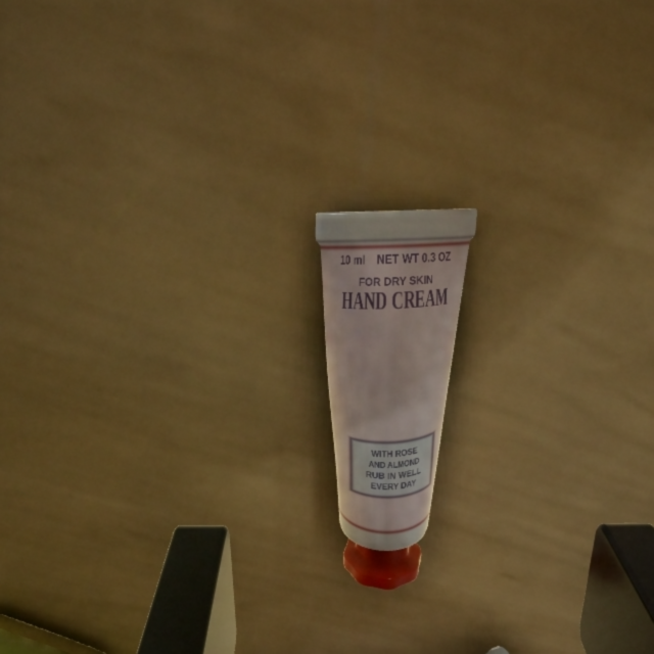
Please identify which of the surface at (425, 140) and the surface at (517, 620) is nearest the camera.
The surface at (425, 140).

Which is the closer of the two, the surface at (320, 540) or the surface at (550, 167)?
The surface at (550, 167).

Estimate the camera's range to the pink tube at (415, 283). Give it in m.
0.127 m.

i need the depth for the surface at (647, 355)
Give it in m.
0.141 m.

